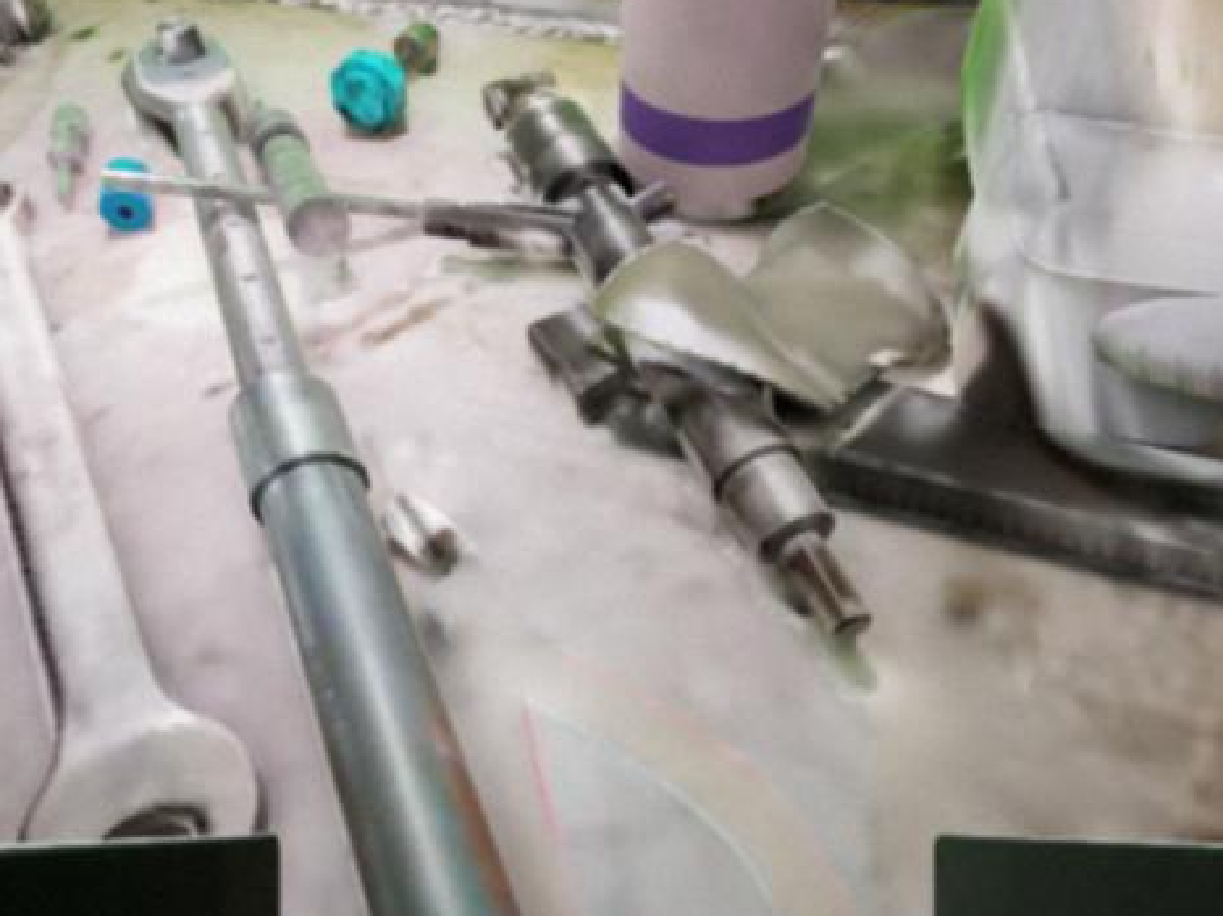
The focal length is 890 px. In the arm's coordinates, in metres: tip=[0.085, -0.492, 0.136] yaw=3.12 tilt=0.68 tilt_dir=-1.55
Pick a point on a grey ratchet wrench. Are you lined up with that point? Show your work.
Grey ratchet wrench: at (400, 757)
Spot straight below the gripper: below the image
Error right in the image: about -0.036 m
Error up in the image: about 0.036 m
Image right, in the arm's axes = (cos(yaw), sin(yaw)) = (cos(3.12), sin(3.12)) = (-1.000, 0.022)
Image up, in the arm's axes = (-sin(yaw), cos(yaw)) = (-0.022, -1.000)
Move = error right * image right + error up * image up = -0.036 * (-1.000, 0.022) + 0.036 * (-0.022, -1.000) = (0.035, -0.037) m
Goal = tip + move = (0.085, -0.492) + (0.035, -0.037) = (0.120, -0.529) m
Length of the move = sqrt(0.035^2 + (-0.037)^2) = 0.051 m
Lined up (within 0.02 m)? 0.051 >= 0.02, so no
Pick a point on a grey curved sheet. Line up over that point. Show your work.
Grey curved sheet: at (822, 347)
Spot straight below the gripper: below the image
Error right in the image: about 0.063 m
Error up in the image: about 0.148 m
Image right, in the arm's axes = (cos(yaw), sin(yaw)) = (cos(3.12), sin(3.12)) = (-1.000, 0.022)
Image up, in the arm's axes = (-sin(yaw), cos(yaw)) = (-0.022, -1.000)
Move = error right * image right + error up * image up = 0.063 * (-1.000, 0.022) + 0.148 * (-0.022, -1.000) = (-0.066, -0.147) m
Goal = tip + move = (0.085, -0.492) + (-0.066, -0.147) = (0.019, -0.639) m
Length of the move = sqrt((-0.066)^2 + (-0.147)^2) = 0.161 m
Lined up already (within 0.02 m)? 0.161 >= 0.02, so no
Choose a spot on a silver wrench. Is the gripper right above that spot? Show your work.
Silver wrench: at (111, 667)
Spot straight below the gripper: below the image
Error right in the image: about -0.107 m
Error up in the image: about 0.066 m
Image right, in the arm's axes = (cos(yaw), sin(yaw)) = (cos(3.12), sin(3.12)) = (-1.000, 0.022)
Image up, in the arm's axes = (-sin(yaw), cos(yaw)) = (-0.022, -1.000)
Move = error right * image right + error up * image up = -0.107 * (-1.000, 0.022) + 0.066 * (-0.022, -1.000) = (0.106, -0.068) m
Goal = tip + move = (0.085, -0.492) + (0.106, -0.068) = (0.191, -0.560) m
Length of the move = sqrt(0.106^2 + (-0.068)^2) = 0.126 m
Lined up (within 0.02 m)? 0.126 >= 0.02, so no
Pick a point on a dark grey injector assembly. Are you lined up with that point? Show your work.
Dark grey injector assembly: at (536, 122)
Spot straight below the gripper: below the image
Error right in the image: about -0.013 m
Error up in the image: about 0.244 m
Image right, in the arm's axes = (cos(yaw), sin(yaw)) = (cos(3.12), sin(3.12)) = (-1.000, 0.022)
Image up, in the arm's axes = (-sin(yaw), cos(yaw)) = (-0.022, -1.000)
Move = error right * image right + error up * image up = -0.013 * (-1.000, 0.022) + 0.244 * (-0.022, -1.000) = (0.008, -0.244) m
Goal = tip + move = (0.085, -0.492) + (0.008, -0.244) = (0.093, -0.736) m
Length of the move = sqrt(0.008^2 + (-0.244)^2) = 0.244 m
Lined up (within 0.02 m)? 0.244 >= 0.02, so no
